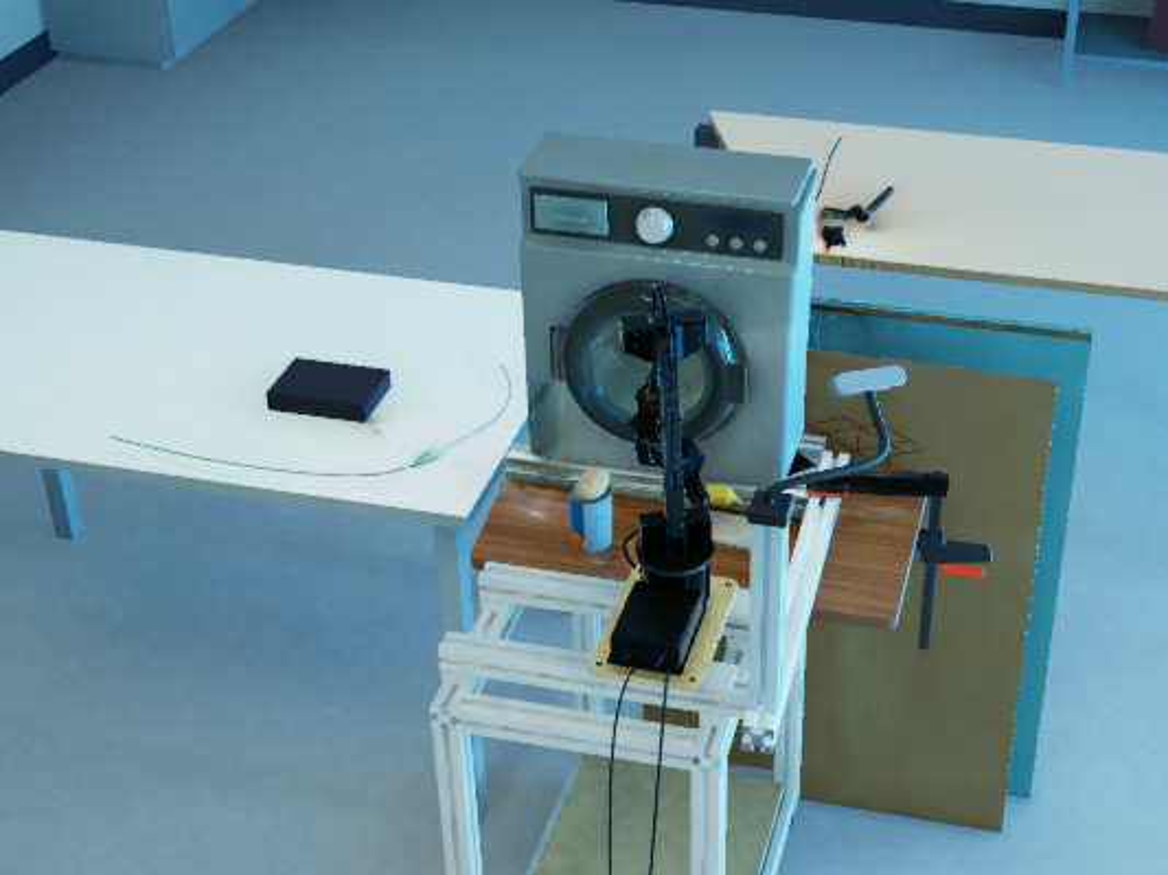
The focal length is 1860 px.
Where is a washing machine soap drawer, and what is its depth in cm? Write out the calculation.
Pixel: (546, 207)
Opposite edges: (535, 210), (606, 218)
Size in pixels = √((606 − 535)² + (218 − 210)²) = 71 px
Actual size ≈ 10.1 cm
Distance = focal length × actual size / size in pixels = 1860 × 10.1 / 71 = 264.6 cm
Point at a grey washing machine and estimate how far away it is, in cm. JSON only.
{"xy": [768, 255], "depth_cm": 248.0}
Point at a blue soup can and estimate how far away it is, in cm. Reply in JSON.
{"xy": [592, 525], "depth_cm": 256.7}
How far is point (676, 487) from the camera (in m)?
2.311
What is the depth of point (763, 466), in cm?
264.1
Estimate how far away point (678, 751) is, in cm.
228.8
